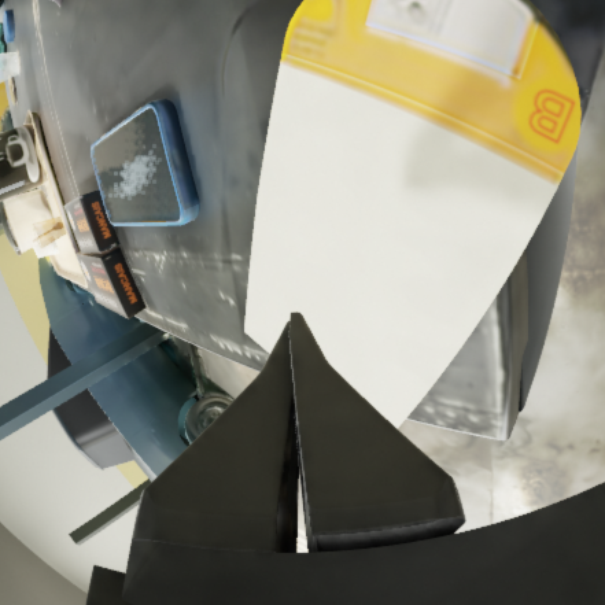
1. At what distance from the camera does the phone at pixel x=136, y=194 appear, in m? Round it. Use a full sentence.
By my estimate, the phone at pixel x=136, y=194 is 0.25 metres from the camera.
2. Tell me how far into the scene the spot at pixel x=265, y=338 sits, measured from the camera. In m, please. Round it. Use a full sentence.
The spot at pixel x=265, y=338 sits 0.24 metres from the camera.
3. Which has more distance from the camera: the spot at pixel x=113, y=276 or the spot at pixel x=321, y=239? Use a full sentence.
Of the pair the spot at pixel x=321, y=239 and the spot at pixel x=113, y=276, the one farther out is the spot at pixel x=113, y=276.
